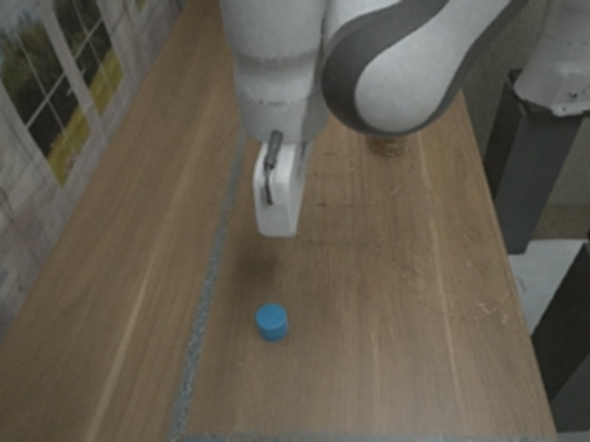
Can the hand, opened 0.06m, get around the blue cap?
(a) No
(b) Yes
(b) Yes
